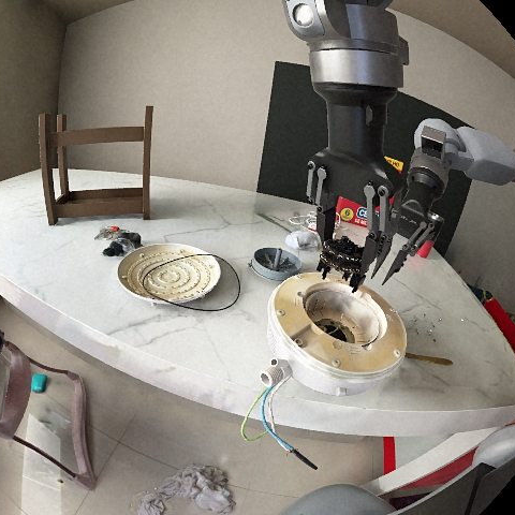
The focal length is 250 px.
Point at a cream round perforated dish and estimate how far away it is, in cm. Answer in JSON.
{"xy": [181, 276], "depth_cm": 47.3}
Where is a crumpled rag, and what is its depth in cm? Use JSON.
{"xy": [197, 477], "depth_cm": 71.9}
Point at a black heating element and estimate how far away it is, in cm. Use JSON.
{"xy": [332, 258], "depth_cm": 25.7}
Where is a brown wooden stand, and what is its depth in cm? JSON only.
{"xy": [116, 199], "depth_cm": 77.8}
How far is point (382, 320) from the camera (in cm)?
27.2
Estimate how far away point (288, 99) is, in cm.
157.8
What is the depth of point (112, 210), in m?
0.67
